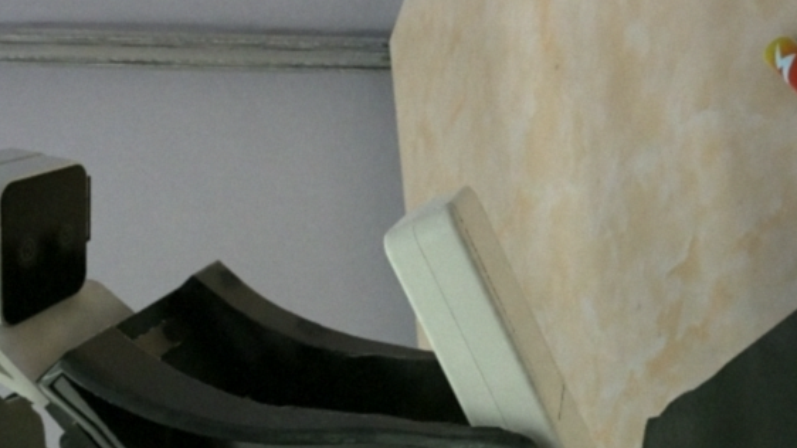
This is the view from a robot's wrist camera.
From where the fingers are now, what move reaches the red battery @ 779,54? Give all three directions. 5.4in to the right / 0.9in up / 7.7in forward
What is the up/down distance the TCP must travel in the tool frame to align with point 485,427? 2.4in down
Compute the lateral displacement of point 485,427 from the center of the fingertips. 1.3in to the right
Does point 624,338 appear on the right-hand side relative to the gripper? yes
From the camera, how far is point 624,338? approx. 15.7in
From the fingertips, how far forward (along the gripper axis) is point 485,427? approx. 3.9in
